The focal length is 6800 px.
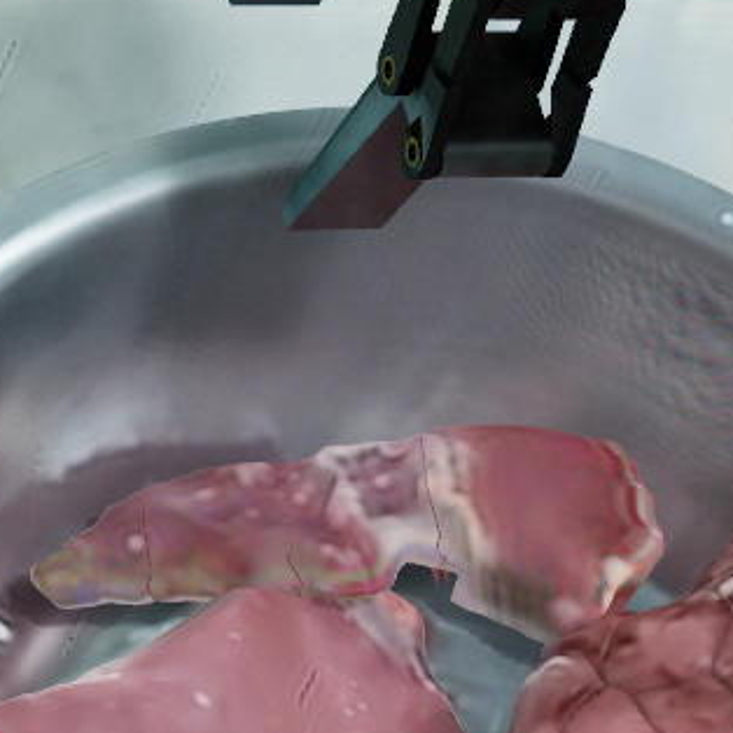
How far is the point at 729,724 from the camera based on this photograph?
1505 mm

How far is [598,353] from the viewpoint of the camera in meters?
1.551

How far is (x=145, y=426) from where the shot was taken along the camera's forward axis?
1562 millimetres

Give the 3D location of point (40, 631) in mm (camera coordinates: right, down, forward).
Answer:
(-75, 61, 1559)

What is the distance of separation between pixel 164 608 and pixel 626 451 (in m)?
0.112

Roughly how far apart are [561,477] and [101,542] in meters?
0.105

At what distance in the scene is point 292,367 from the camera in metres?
1.564

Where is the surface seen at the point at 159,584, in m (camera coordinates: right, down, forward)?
(-0.047, 0.049, 1.540)

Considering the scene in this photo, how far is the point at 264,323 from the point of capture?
1.555 m

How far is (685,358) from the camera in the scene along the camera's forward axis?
1540 mm

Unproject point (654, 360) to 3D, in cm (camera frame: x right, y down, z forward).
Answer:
(6.5, -0.1, 154.5)

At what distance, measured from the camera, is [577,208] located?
5.005ft

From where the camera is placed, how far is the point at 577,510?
1.532m

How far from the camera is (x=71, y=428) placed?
5.094 feet

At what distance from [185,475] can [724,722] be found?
5.58 inches
